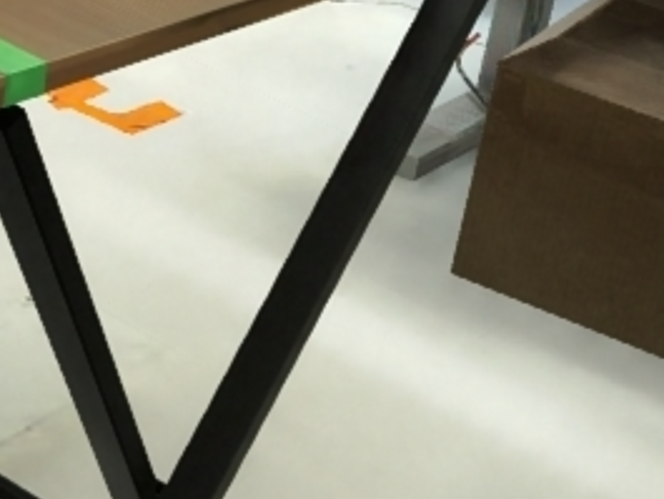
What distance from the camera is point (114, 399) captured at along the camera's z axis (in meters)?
0.970

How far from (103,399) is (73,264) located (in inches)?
4.11

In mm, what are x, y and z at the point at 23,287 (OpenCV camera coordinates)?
(-332, 41, 1993)

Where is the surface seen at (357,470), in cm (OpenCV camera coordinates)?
(2.5, 21.6, 179.5)

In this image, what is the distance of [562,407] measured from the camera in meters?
1.962

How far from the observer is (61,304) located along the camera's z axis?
0.903 metres

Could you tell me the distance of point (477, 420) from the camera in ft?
6.272

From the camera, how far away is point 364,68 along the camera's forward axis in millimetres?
2698

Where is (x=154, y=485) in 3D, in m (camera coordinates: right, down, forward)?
(-0.101, 0.134, 1.046)

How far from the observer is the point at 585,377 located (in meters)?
2.026

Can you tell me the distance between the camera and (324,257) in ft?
3.414

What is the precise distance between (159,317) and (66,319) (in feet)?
3.524

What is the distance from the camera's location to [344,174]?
104.9cm

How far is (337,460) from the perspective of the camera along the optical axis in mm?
1804
